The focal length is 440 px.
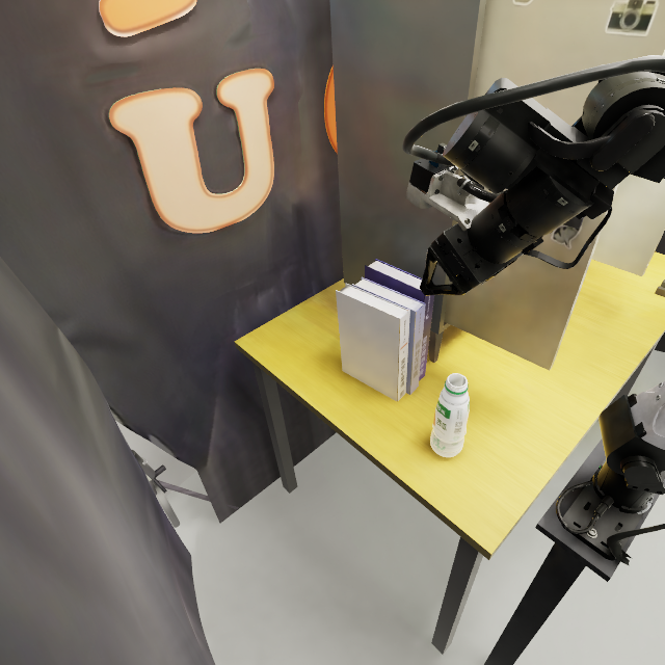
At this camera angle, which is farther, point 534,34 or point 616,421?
point 534,34

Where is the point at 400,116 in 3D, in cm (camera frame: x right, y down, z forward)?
(12.5, -39.5, 81.2)

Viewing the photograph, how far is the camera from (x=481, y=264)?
0.446m

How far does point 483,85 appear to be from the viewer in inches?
27.55

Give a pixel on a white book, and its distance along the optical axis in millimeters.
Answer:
[369, 358], 1004 millimeters

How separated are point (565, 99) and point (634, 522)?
584 millimetres

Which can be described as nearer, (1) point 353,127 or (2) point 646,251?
(1) point 353,127

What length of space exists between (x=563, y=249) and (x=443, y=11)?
1.361 ft

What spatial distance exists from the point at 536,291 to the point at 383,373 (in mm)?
358

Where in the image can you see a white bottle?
(452, 425)

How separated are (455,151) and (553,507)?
0.501 meters

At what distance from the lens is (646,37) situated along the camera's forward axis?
1.768ft

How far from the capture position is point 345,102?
0.895 meters

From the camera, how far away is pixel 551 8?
0.590 meters

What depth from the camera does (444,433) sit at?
2.803 ft

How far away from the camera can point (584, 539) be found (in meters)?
0.568

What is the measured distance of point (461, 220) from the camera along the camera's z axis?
44.9 cm

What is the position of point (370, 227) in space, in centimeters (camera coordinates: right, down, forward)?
(8.7, -24.2, 101.7)

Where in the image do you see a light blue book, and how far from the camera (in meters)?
(414,317), 0.888 meters

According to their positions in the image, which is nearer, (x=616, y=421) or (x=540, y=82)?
(x=540, y=82)
